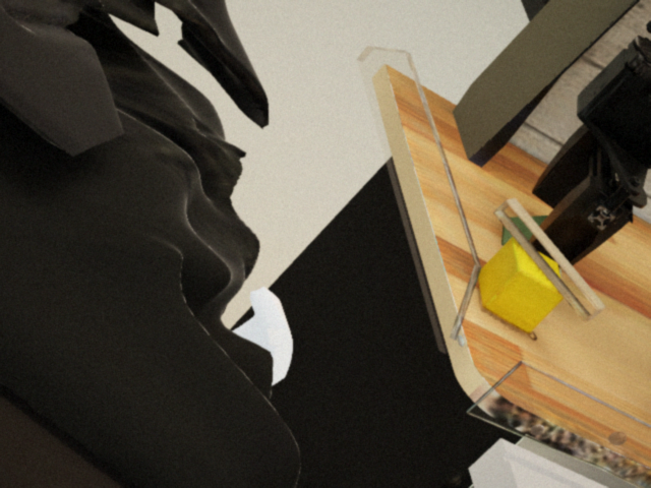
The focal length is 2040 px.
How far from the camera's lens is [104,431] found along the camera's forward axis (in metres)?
0.781

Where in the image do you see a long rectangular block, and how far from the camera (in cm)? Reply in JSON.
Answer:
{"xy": [532, 227], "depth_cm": 97.5}

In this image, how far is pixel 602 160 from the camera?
103.3 cm

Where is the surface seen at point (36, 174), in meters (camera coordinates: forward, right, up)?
(0.822, -0.117, 0.028)

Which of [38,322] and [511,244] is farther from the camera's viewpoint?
[511,244]

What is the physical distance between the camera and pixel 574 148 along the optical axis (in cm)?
105.7

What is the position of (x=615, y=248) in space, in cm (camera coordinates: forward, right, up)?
(114.3, 16.3, -0.3)

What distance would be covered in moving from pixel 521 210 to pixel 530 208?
0.404 ft

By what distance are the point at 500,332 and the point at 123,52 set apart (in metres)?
0.222

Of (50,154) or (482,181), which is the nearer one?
(50,154)

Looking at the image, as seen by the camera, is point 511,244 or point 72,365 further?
point 511,244

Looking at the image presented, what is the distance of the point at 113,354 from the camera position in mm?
794

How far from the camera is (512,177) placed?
3.660 feet

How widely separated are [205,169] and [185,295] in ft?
0.284

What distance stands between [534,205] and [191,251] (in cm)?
32.6

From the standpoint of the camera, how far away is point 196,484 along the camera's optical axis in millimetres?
791

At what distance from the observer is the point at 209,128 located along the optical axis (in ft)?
3.028

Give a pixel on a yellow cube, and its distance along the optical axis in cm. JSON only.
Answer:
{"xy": [505, 278], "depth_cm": 96.8}

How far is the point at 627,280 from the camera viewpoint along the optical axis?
112.1cm
